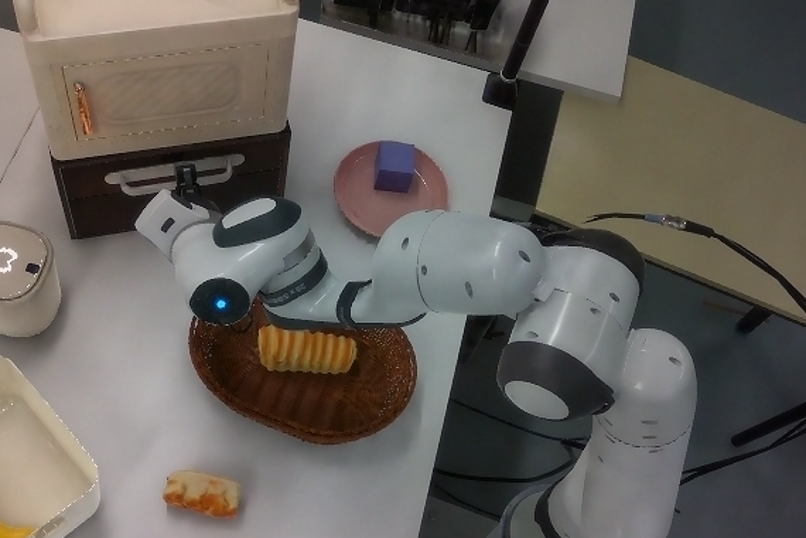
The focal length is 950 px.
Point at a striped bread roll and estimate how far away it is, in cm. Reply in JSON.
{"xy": [303, 358], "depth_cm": 144.2}
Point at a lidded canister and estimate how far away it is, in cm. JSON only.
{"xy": [3, 285], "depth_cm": 133.7}
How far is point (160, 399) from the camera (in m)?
1.44
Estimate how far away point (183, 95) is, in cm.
129.4
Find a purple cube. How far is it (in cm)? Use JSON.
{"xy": [396, 160], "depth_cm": 160.2}
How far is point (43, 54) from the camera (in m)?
1.16
